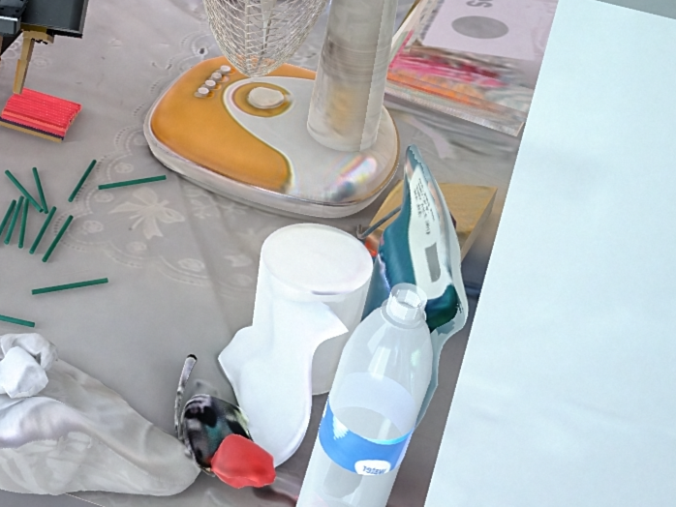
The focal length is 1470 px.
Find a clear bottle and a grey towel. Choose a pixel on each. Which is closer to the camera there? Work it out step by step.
Clear bottle: pixel (371, 418), depth: about 107.1 cm
Grey towel: pixel (21, 385), depth: about 120.0 cm
Comparison: 107.1 < 120.0
Closer: clear bottle
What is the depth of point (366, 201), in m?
1.531
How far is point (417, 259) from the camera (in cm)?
128.0
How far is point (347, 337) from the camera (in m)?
1.298
